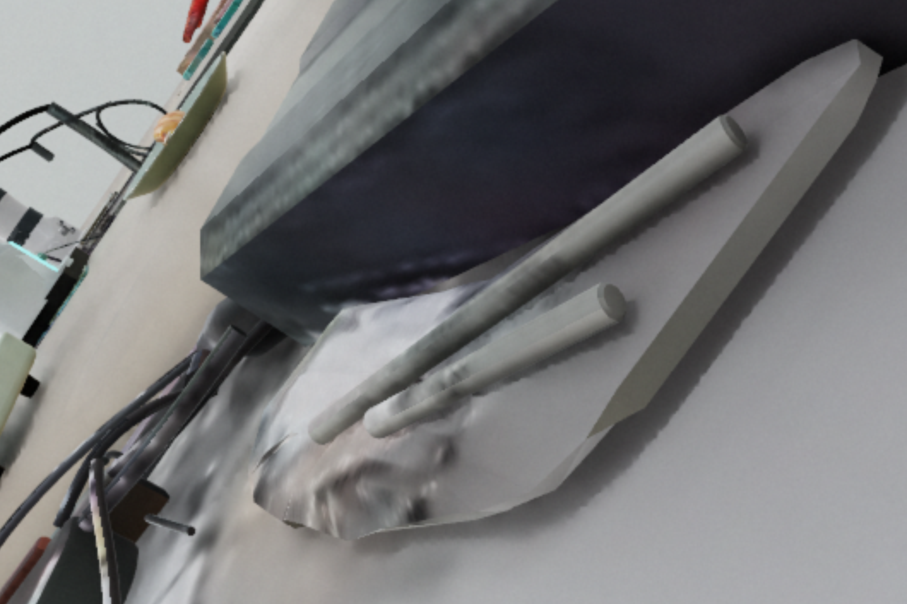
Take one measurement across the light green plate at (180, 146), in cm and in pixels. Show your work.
True span ~ 16.5 cm
Edge pixels: (141, 195), (226, 66)
Span in the image = sqrt((226 - 141)**2 + (195 - 66)**2) = 154 px
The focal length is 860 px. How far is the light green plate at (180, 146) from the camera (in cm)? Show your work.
Distance = focal length * true span / span in the image = 860 * 16.5 / 154 = 92.1 cm
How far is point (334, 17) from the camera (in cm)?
26.8
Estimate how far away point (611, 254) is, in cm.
13.2
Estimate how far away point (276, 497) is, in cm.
19.4
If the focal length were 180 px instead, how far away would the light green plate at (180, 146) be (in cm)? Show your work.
Distance = focal length * true span / span in the image = 180 * 16.5 / 154 = 19.3 cm
